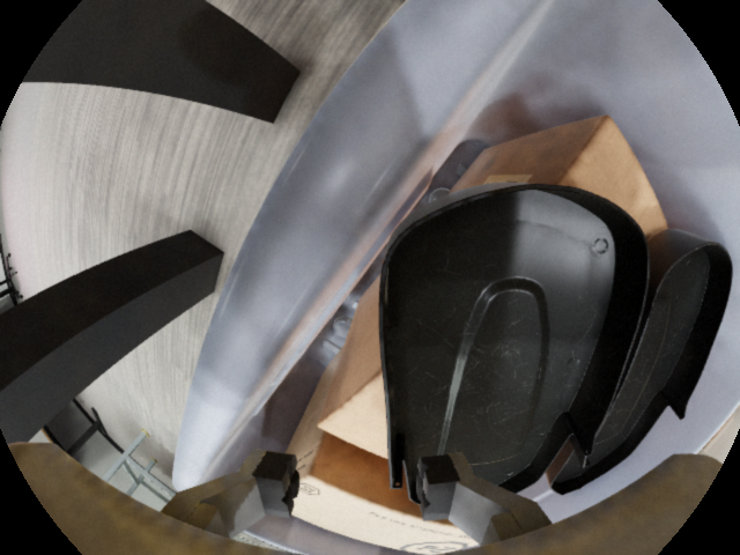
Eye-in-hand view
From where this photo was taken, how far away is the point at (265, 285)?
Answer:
Depth: 73 mm.
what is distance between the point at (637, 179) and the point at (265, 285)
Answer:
About 206 mm apart.
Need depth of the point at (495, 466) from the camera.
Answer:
206 mm.
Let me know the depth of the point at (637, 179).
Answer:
Approximately 104 mm.
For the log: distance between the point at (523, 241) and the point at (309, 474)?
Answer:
About 239 mm apart.
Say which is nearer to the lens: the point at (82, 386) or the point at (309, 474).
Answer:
The point at (309, 474) is nearer the lens.
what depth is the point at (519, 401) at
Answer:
Its depth is about 167 mm.
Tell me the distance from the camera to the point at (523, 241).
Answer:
About 126 mm from the camera.
